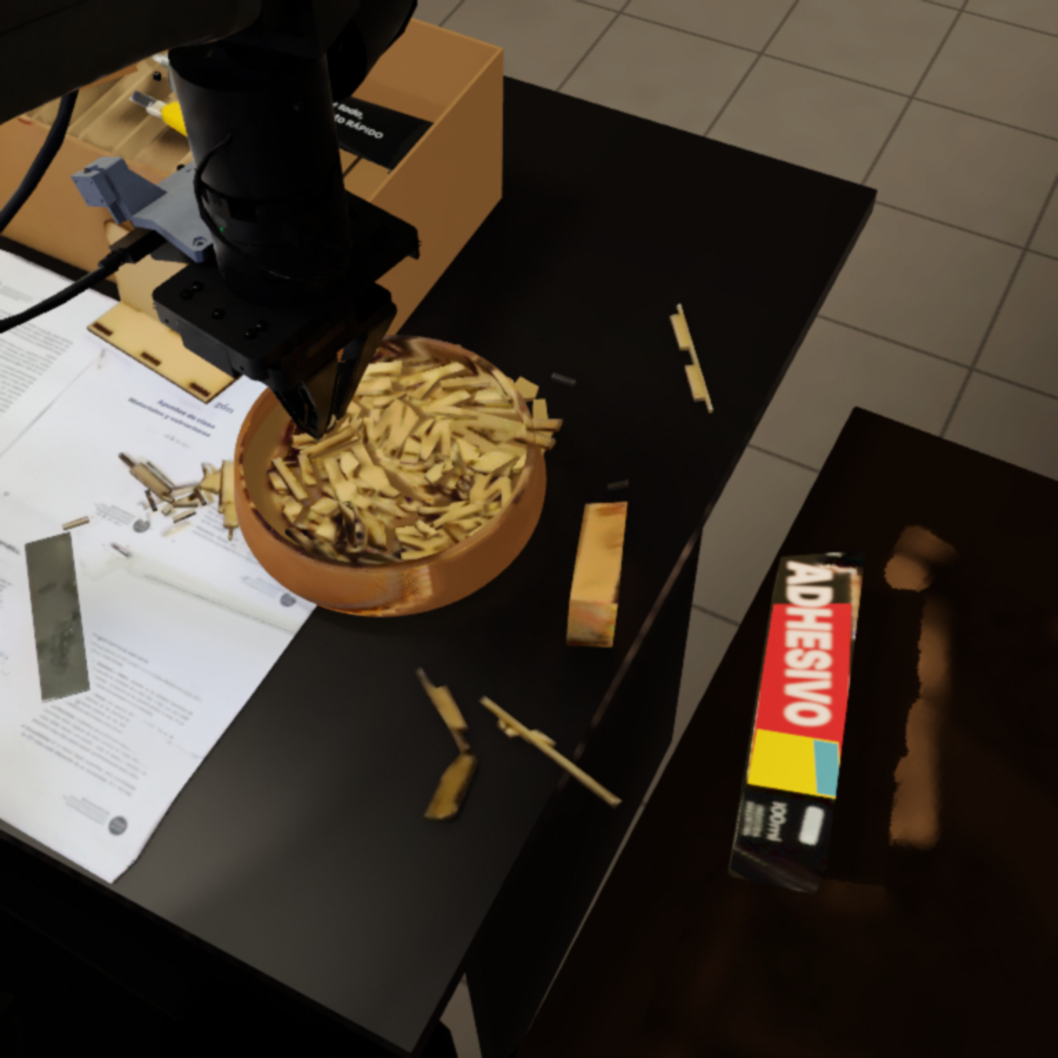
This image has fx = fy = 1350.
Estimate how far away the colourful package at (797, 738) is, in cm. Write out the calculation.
Physical span ≈ 18.9 cm
Opposite edges: (774, 885), (827, 553)
Apparent span = sqrt((827 - 774)^2 + (885 - 553)^2) = 336 px
Depth = focal length * physical span / apparent span = 1350 * 18.9 / 336 = 75.9 cm
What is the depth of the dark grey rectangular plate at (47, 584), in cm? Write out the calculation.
Physical span ≈ 2.4 cm
Opposite edges: (33, 620), (81, 614)
Apparent span = sqrt((81 - 33)^2 + (620 - 614)^2) = 48 px
Depth = focal length * physical span / apparent span = 1350 * 2.4 / 48 = 67.5 cm
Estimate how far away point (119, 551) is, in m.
0.710
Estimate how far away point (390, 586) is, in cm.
65.3
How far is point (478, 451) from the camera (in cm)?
70.9
